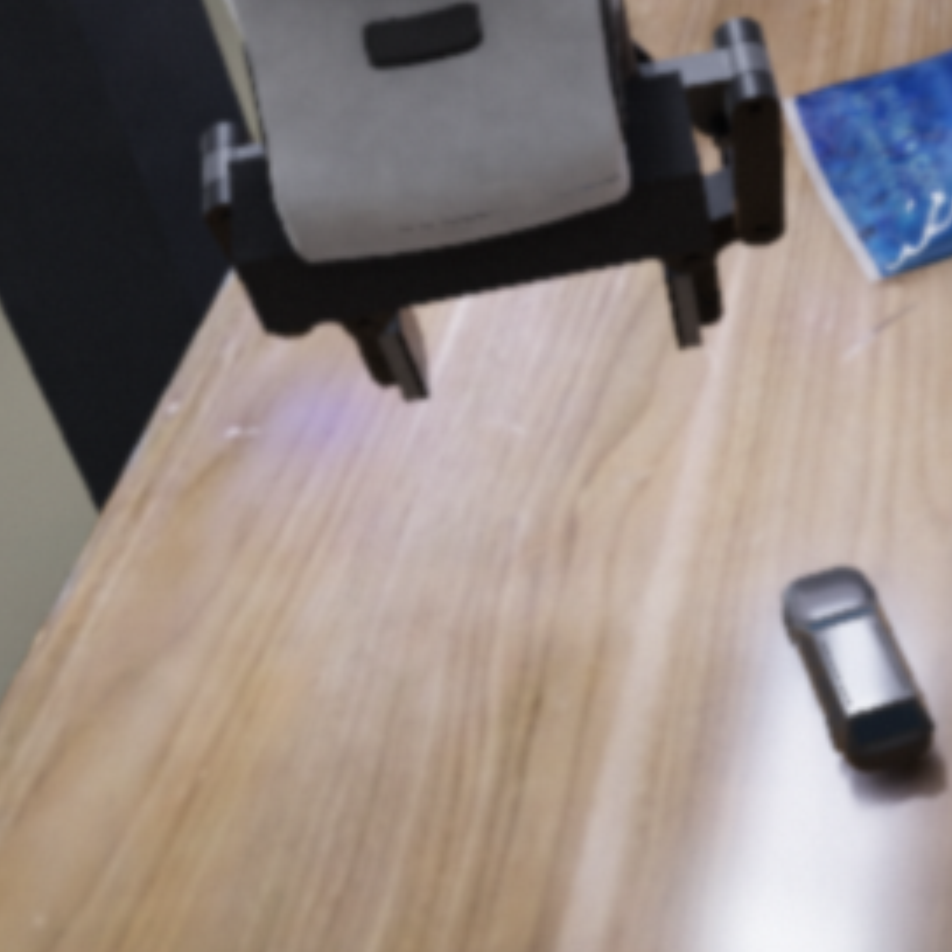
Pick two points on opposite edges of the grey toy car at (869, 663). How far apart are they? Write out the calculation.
Physical size ≈ 2.9 cm
Edge pixels: (812, 687), (902, 650)
Apparent size = √((902 − 812)² + (687 − 650)²) = 97 px
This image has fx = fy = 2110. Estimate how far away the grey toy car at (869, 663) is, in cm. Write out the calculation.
Depth = focal length × physical size ÷ apparent size = 2110 × 2.9 ÷ 97 = 63.1 cm
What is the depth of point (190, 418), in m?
0.81
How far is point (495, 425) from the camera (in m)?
0.77
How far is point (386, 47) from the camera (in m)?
0.38
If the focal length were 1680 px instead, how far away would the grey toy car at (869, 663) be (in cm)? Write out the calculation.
Depth = focal length × physical size ÷ apparent size = 1680 × 2.9 ÷ 97 = 50.2 cm
